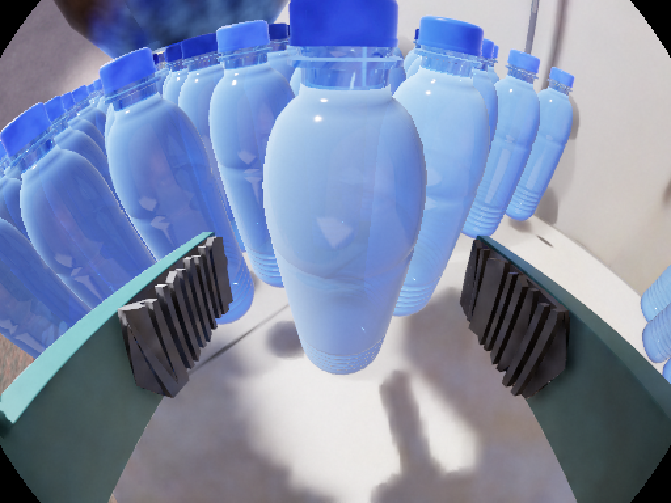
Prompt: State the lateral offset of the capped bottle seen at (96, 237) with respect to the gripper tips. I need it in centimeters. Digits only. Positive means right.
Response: -12.1

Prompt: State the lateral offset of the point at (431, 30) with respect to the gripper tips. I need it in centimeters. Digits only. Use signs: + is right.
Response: 3.4

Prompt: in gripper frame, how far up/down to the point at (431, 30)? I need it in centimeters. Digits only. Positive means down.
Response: -8.9

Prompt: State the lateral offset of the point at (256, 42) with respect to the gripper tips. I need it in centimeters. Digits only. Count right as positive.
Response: -4.4

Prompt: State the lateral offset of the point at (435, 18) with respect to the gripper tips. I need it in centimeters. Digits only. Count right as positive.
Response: 3.5

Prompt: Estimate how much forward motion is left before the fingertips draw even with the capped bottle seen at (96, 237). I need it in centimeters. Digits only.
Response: 1.5

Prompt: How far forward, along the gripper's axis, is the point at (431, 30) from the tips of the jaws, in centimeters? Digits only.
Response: 3.2

